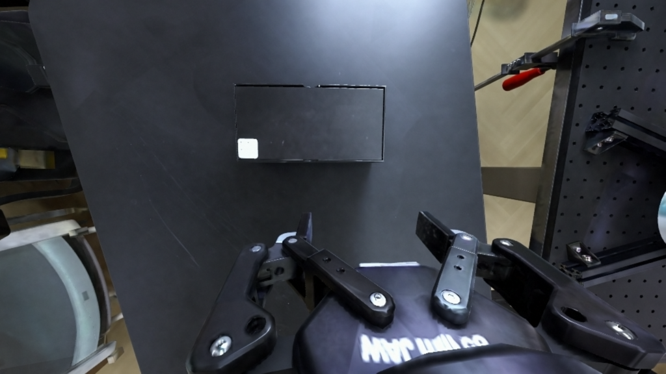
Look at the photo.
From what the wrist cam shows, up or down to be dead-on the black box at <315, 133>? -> Up.
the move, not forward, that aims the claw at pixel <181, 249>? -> 0.292 metres left; 0.138 metres down.
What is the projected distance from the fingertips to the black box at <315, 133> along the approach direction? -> 0.116 metres.
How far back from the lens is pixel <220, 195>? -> 0.338 metres.
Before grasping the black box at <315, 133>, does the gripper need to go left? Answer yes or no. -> Yes.
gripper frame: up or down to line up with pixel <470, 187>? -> Down.
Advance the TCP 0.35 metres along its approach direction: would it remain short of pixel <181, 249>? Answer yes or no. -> No.
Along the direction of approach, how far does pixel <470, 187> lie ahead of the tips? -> 0.173 metres.
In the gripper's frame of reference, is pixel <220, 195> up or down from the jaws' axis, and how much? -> 0.042 metres down.
